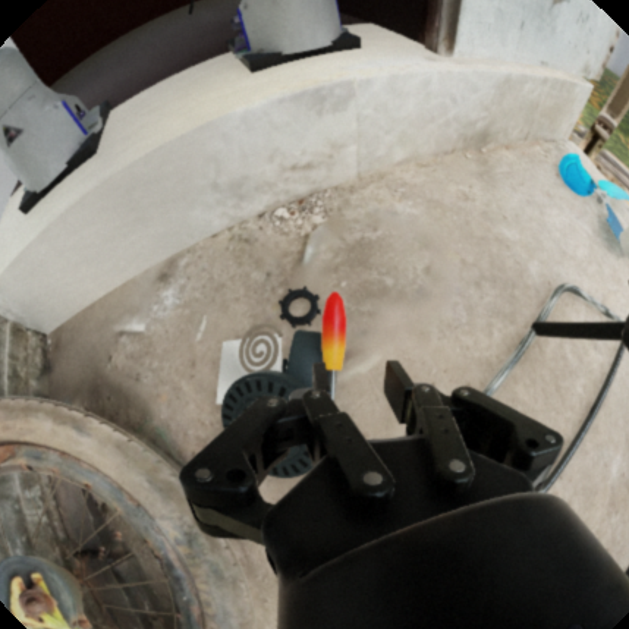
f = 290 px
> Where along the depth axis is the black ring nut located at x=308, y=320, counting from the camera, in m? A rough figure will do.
Roughly 0.35 m from the viewpoint.
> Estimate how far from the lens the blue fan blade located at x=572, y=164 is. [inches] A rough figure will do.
I'd say 15 in.
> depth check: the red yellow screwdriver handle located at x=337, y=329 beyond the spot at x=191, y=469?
yes
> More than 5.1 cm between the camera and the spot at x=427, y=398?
yes
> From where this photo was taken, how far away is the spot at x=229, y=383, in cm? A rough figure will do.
It's roughly 33 cm from the lens.
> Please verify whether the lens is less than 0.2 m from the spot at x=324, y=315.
no
